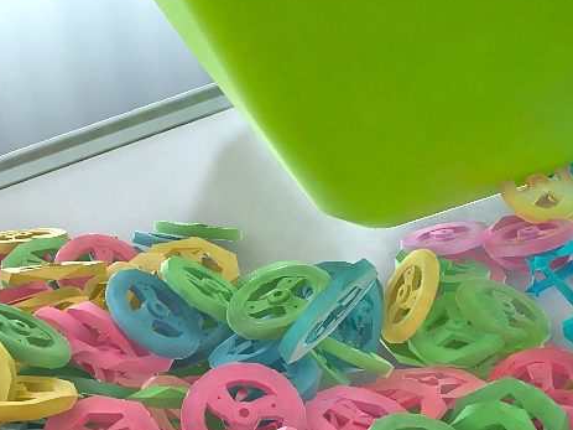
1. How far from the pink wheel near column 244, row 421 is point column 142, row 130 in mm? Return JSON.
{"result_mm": 221}
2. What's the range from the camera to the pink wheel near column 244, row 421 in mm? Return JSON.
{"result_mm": 286}
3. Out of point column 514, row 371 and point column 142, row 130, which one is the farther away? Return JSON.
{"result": "point column 142, row 130"}
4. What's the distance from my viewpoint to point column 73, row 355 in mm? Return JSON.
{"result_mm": 310}
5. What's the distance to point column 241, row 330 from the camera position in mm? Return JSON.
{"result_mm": 313}
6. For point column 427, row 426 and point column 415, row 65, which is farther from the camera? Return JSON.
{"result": "point column 415, row 65"}
